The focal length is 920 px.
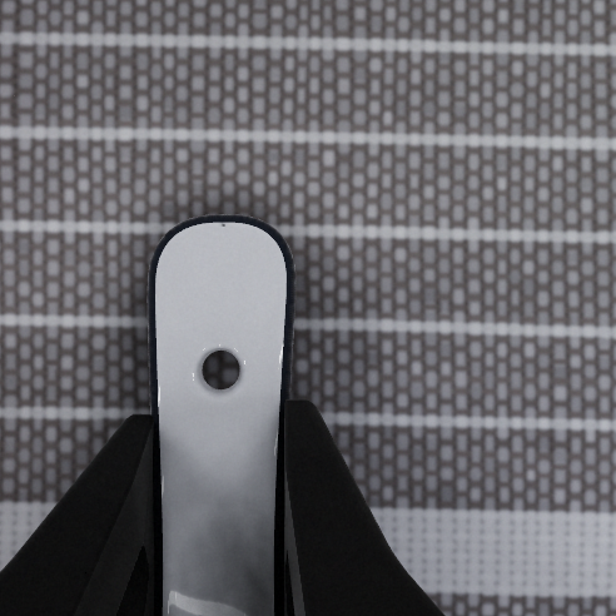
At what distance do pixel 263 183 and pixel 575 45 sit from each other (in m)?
0.046

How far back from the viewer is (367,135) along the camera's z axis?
0.125 metres

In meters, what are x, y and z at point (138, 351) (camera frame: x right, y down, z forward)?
(-0.023, 0.006, 0.125)

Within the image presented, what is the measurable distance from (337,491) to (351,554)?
0.010m

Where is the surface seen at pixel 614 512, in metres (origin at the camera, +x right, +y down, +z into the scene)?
(0.042, 0.028, 0.126)

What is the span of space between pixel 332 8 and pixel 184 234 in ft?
0.131

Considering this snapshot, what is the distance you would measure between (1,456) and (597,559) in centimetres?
8.3

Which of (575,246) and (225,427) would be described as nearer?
(225,427)

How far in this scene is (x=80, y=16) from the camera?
0.408 feet

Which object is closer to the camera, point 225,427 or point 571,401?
point 225,427

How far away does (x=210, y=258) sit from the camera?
0.355ft

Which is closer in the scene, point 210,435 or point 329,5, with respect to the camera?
point 210,435

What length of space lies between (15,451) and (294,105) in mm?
61

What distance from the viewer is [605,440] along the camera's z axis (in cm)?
12.6

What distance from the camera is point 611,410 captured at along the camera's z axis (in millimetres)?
126

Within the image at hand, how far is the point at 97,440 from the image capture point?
0.124 metres

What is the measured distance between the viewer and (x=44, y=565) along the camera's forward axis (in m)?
0.074

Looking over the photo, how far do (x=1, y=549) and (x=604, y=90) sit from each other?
0.103 meters

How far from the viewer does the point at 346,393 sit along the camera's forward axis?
125 mm

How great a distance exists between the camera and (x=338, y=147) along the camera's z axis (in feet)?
0.411

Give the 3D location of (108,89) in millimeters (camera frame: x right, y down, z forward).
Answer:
(-27, -30, 124)
